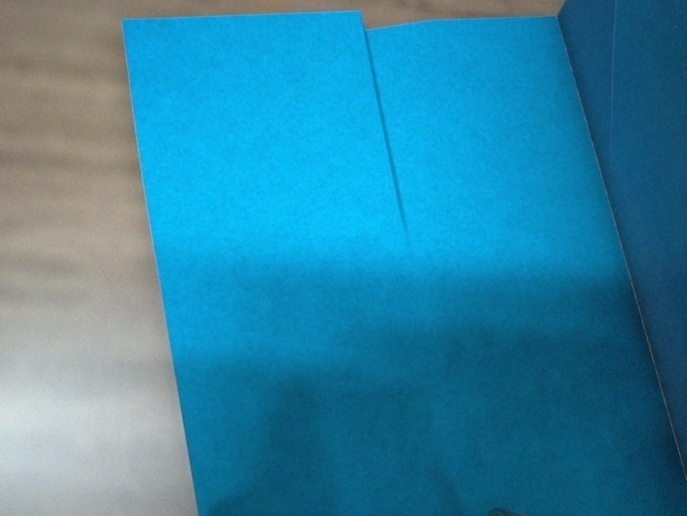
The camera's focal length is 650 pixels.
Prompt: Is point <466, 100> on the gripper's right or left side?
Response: right

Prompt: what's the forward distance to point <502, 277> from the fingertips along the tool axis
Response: about 56 mm

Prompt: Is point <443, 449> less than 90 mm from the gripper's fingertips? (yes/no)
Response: yes

